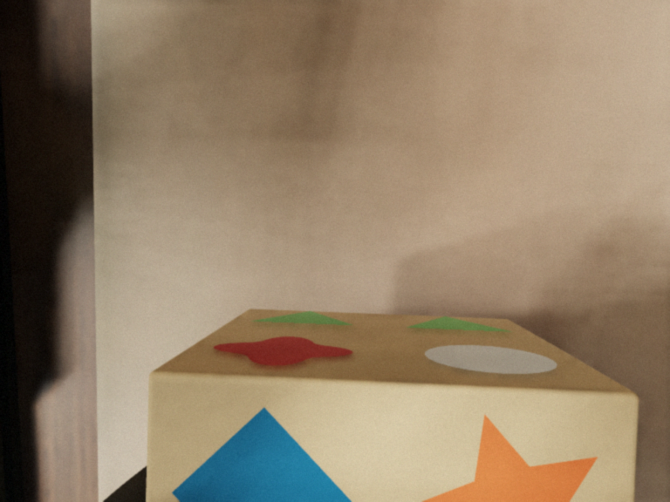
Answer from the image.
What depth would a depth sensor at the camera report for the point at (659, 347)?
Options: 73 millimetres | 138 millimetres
138 millimetres
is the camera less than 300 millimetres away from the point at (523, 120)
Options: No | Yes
Yes
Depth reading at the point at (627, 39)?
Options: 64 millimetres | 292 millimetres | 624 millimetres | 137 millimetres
137 millimetres
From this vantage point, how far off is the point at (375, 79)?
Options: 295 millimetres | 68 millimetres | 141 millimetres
141 millimetres
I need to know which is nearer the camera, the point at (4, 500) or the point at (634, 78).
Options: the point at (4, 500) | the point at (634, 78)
the point at (634, 78)
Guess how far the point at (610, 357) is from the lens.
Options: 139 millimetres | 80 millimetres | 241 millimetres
139 millimetres
